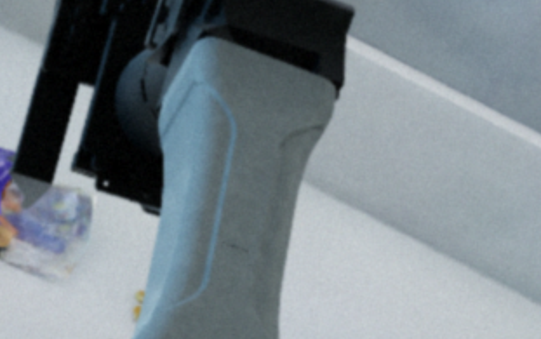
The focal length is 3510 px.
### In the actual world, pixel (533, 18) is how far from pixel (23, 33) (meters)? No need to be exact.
0.3 metres

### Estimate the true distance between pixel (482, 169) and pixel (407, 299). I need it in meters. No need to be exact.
0.1 metres

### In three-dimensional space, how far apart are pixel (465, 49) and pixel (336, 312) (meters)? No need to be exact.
0.2 metres

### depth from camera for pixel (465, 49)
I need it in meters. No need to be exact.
2.3 metres

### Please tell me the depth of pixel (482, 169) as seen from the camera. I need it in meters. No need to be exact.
2.3 metres

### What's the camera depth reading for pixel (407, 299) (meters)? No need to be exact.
2.3 metres

